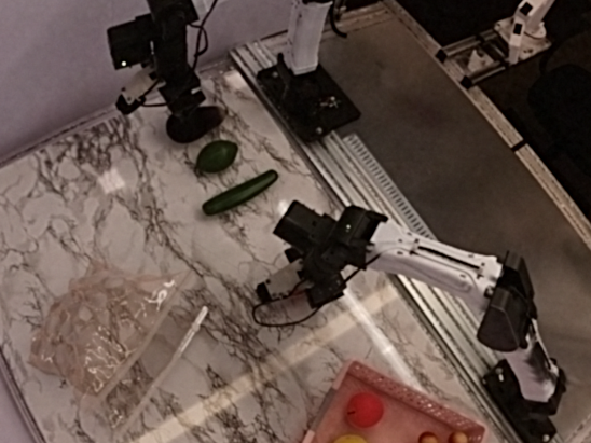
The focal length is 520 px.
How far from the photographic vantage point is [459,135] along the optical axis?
1.21m

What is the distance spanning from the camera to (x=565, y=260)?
111.2 centimetres

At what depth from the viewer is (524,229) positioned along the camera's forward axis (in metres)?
1.13

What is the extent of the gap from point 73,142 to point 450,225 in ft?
2.69

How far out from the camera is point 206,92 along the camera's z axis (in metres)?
1.13

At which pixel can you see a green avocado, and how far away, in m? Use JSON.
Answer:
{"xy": [214, 163], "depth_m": 0.994}

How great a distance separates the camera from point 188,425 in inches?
32.42

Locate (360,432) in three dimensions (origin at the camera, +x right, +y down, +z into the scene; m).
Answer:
(0.113, 0.374, 0.864)

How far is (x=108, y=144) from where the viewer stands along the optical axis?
3.367 feet

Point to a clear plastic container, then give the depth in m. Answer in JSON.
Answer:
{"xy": [93, 352], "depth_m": 0.673}

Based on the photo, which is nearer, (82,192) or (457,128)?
(82,192)

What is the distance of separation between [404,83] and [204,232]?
0.64 metres

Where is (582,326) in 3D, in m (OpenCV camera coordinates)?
(0.654, 0.239, 1.044)

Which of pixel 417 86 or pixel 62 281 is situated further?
pixel 417 86

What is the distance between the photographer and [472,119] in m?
1.24

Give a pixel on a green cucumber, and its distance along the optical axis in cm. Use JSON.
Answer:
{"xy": [216, 205], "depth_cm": 97.2}

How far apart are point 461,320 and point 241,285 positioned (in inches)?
17.45

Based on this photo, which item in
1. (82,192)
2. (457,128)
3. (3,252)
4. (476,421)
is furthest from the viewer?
(457,128)

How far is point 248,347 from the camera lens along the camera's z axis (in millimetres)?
902

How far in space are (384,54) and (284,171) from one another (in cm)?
46.6
